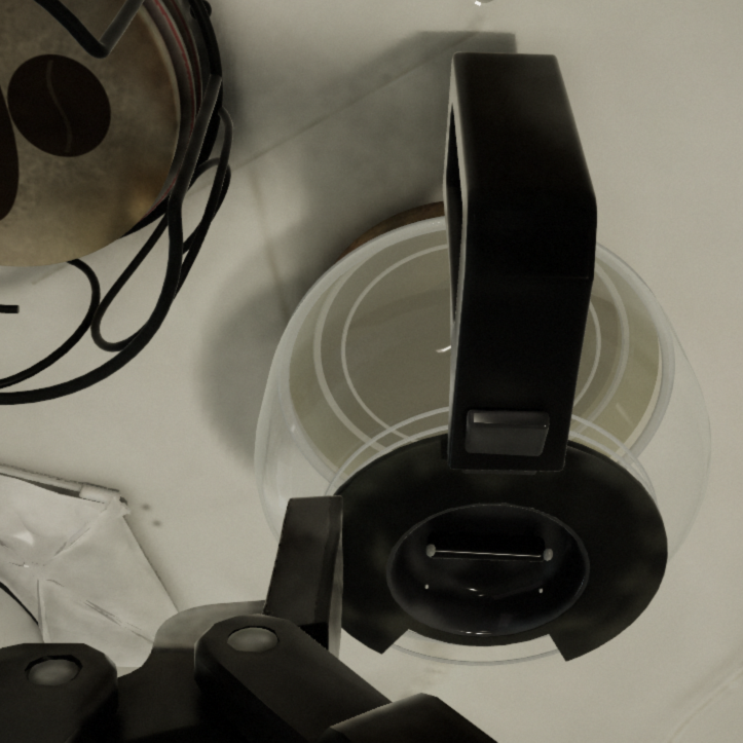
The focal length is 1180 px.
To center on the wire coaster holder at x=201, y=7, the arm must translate left.
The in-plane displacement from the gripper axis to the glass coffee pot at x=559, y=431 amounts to 0.9 centimeters to the right and 1.6 centimeters down.
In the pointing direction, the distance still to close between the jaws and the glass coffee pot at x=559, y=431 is 9.4 centimeters.
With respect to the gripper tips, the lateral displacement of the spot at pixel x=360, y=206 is 3.7 centimeters to the left.
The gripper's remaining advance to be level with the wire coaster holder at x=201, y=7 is 17.0 centimeters.
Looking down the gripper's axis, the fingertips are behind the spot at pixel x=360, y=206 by 20.2 centimeters.
